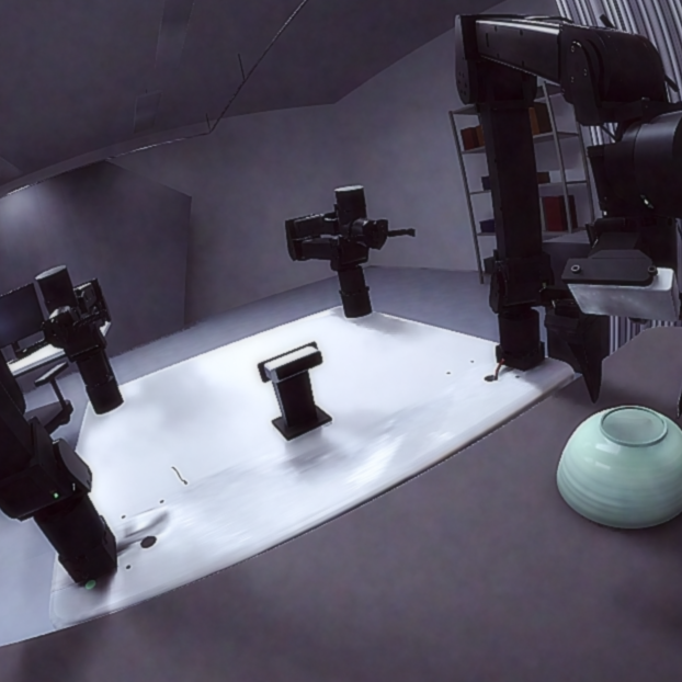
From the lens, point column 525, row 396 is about forty-eight centimetres away.
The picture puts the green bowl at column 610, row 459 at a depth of twenty-seven centimetres.
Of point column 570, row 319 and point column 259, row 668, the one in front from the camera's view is point column 259, row 668.
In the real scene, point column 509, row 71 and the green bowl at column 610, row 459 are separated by forty-two centimetres, point to point.
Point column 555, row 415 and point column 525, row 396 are six centimetres apart.
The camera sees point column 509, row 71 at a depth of thirty-eight centimetres.
